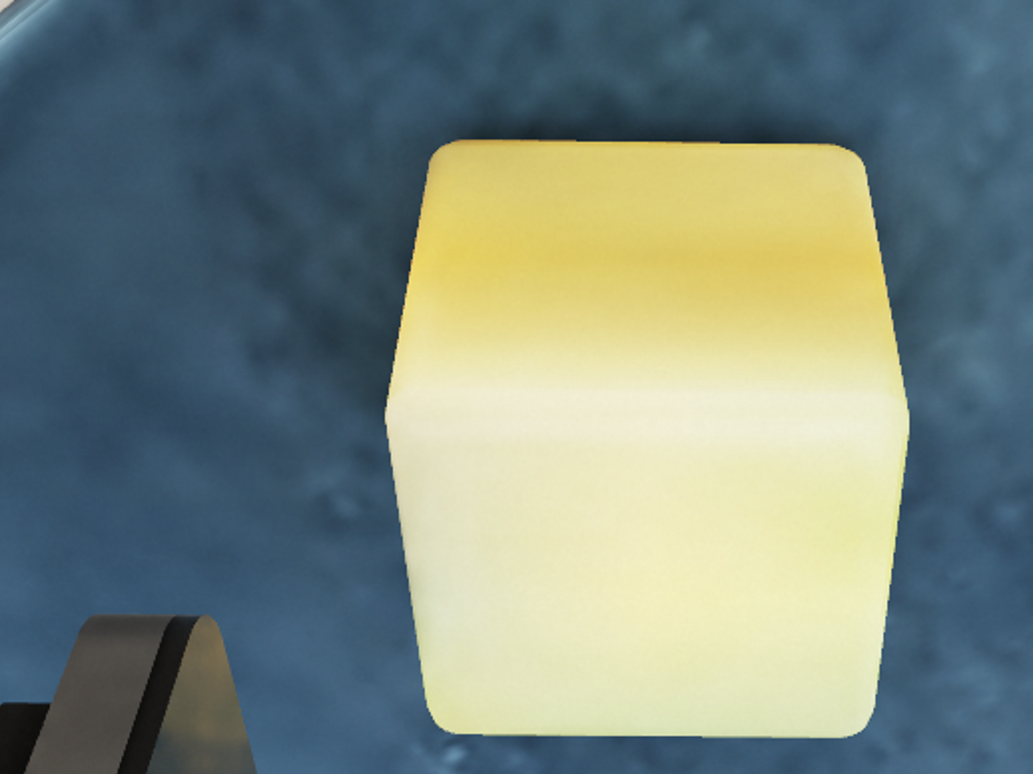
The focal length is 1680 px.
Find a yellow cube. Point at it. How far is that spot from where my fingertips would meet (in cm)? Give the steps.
Where the fingertips would meet: at (682, 735), depth ≈ 10.8 cm
Yellow cube: at (601, 535), depth ≈ 11.9 cm
Ahead = object depth − fingertip depth = 11.9 − 10.8 = 1.1 cm
Right of the fingertips ≈ -0.6 cm
Down from the fingertips ≈ -1.3 cm
Straight-line distance = √(ahead² + right² + down²) = √(1.1² + (-0.6)² + (-1.3)²) = 1.8 cm
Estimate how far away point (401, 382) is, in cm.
11.5
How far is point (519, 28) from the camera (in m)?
0.133
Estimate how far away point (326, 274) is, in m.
0.148
